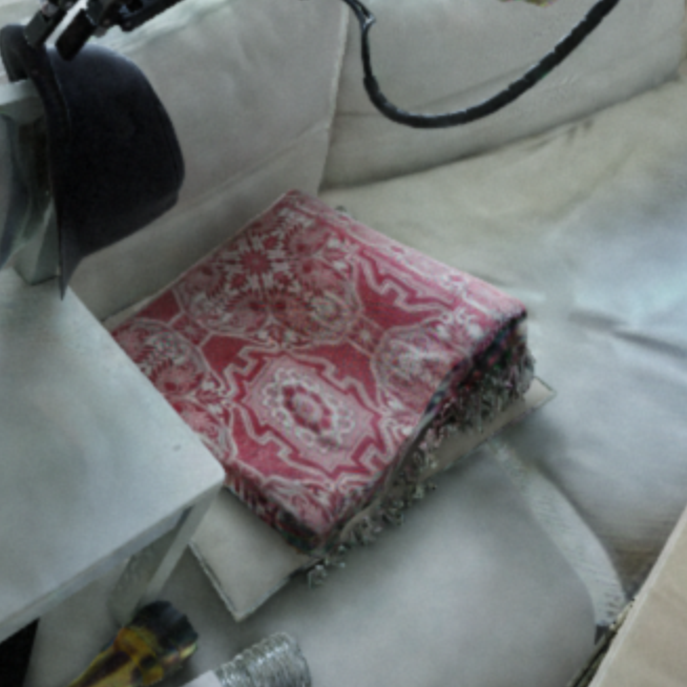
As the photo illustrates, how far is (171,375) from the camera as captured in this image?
1.134m

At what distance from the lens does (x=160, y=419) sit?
3.001 ft

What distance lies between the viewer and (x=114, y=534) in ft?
2.727

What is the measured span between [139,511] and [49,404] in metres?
0.125

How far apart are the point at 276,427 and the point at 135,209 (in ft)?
1.108

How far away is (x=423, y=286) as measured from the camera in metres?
1.184

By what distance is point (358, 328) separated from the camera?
119.6 centimetres

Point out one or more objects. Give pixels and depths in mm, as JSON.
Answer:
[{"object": "black hat", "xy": [110, 181], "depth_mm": 820}, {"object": "red patterned folded cloth", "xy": [370, 332], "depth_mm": 1191}]

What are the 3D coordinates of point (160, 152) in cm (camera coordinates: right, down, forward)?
(-15.2, -15.8, 83.1)

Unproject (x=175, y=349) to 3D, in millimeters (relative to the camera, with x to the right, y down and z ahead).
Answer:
(-191, 7, 1157)

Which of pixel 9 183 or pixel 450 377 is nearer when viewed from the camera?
pixel 9 183

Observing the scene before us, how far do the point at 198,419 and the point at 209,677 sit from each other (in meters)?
0.258

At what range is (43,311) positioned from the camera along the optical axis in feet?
3.087

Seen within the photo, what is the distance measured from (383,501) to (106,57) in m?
0.582

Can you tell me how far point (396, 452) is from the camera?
1.127m

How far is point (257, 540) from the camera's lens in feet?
3.504
